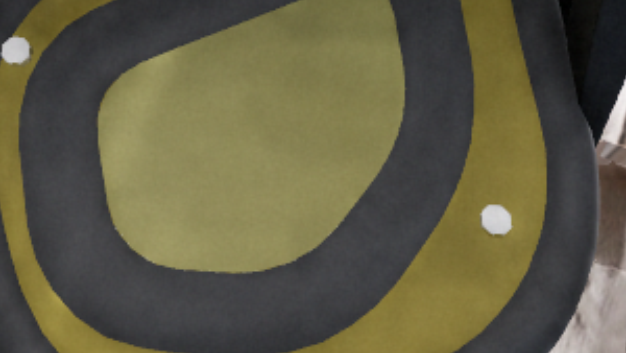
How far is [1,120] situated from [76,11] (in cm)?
1.5

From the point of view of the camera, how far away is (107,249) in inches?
3.89

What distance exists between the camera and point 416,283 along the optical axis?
101mm

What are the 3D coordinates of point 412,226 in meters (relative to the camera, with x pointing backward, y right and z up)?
(-0.102, 0.011, -0.005)

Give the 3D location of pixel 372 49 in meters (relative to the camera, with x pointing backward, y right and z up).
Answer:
(-0.109, 0.007, 0.015)

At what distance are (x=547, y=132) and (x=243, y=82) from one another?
0.035 m

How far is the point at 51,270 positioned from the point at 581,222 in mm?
57

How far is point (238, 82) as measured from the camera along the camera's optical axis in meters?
0.106

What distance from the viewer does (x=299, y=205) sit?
0.102m

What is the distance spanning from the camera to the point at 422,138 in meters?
0.105

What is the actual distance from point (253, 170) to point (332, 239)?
11 millimetres

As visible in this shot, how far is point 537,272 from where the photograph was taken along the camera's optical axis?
0.102 metres

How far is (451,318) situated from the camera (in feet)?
0.327

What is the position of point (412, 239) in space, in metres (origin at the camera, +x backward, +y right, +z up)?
(-0.101, 0.011, -0.007)

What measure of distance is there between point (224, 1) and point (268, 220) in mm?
27

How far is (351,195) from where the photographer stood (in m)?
0.103

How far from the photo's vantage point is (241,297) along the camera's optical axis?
9.8 centimetres
